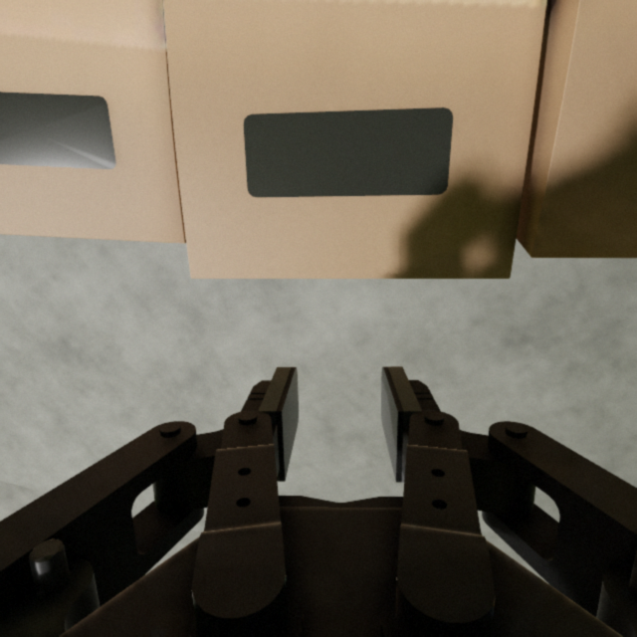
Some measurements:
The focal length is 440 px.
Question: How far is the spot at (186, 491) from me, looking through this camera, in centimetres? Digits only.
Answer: 10.8

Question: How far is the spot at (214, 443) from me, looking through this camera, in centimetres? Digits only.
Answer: 11.3

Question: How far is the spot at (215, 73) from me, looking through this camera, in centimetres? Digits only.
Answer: 16.8

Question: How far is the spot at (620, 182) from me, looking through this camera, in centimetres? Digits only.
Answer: 15.4

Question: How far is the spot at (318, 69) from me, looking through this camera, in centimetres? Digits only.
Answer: 16.4

